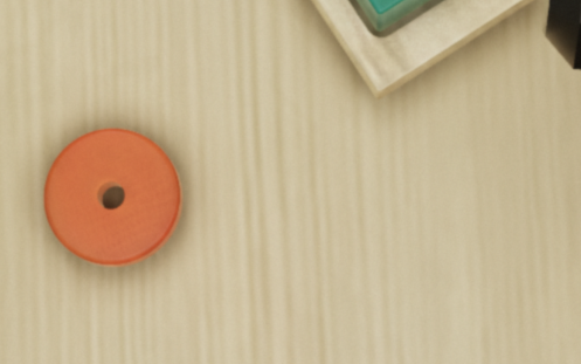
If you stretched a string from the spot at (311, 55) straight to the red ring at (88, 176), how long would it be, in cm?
approx. 7.0 centimeters
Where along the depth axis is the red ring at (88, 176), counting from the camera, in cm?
approx. 51.3 centimeters
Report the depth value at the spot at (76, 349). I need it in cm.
approx. 51.9 centimeters
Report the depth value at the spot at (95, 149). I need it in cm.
approx. 51.4 centimeters
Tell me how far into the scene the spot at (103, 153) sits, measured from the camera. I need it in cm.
approx. 51.4 centimeters
